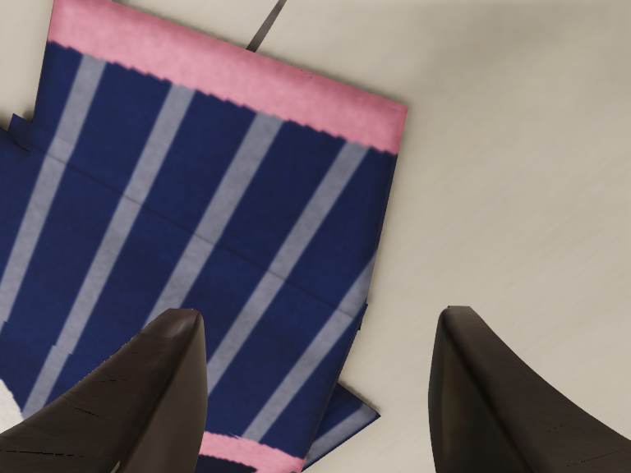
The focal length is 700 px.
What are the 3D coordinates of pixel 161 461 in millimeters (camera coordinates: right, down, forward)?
(-20, 30, 92)

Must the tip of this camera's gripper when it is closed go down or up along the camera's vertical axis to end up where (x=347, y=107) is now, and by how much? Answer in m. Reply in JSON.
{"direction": "up", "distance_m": 0.057}

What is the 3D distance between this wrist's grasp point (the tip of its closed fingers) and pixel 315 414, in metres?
0.14

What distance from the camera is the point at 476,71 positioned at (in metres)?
0.19

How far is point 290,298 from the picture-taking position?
0.23 metres

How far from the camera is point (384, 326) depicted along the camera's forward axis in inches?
9.56

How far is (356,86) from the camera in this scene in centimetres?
19.9

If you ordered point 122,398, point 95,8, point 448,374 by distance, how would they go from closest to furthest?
1. point 122,398
2. point 448,374
3. point 95,8

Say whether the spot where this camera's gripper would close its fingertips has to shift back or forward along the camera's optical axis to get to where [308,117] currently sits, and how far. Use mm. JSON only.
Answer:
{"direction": "forward", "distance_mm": 75}

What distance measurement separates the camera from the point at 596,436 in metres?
0.08

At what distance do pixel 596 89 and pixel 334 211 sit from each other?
81 mm

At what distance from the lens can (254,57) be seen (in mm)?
195

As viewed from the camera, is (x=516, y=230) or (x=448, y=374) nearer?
(x=448, y=374)

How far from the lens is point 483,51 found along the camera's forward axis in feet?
0.62

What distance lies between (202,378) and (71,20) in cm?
12.6

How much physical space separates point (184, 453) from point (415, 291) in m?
0.14

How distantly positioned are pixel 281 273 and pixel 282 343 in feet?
0.10

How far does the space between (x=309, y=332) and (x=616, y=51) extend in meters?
0.13

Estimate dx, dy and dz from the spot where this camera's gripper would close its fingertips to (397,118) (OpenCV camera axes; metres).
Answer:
(0.022, -0.054, 0.071)

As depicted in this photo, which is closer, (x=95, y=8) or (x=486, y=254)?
(x=95, y=8)

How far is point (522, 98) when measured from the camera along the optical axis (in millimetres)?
193

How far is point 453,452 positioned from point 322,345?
0.14m

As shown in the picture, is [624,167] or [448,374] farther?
[624,167]

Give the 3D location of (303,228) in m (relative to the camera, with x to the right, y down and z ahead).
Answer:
(-0.004, -0.002, 0.219)

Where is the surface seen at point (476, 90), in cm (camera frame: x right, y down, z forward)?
(4.4, -4.0, 19.4)

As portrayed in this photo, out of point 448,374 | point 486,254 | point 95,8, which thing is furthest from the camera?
point 486,254

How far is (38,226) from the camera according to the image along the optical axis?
23.4 centimetres
